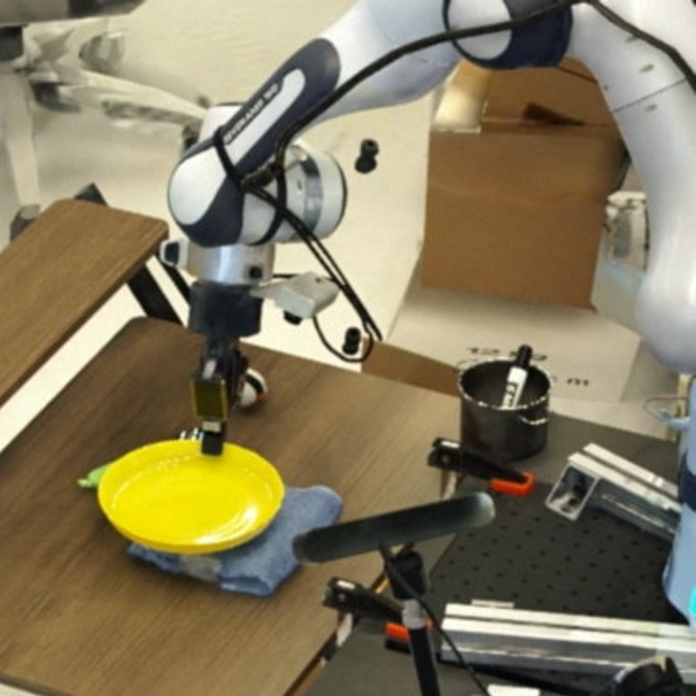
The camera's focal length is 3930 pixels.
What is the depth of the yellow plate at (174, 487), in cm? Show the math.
Real size ≈ 18.4 cm
Opposite edges: (98, 497), (283, 497)
Apparent size = 283 - 98 = 185 px
Depth = focal length * real size / apparent size = 3930 * 18.4 / 185 = 390.9 cm
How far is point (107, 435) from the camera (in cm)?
412.6
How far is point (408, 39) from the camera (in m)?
3.63
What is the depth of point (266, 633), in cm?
383.3
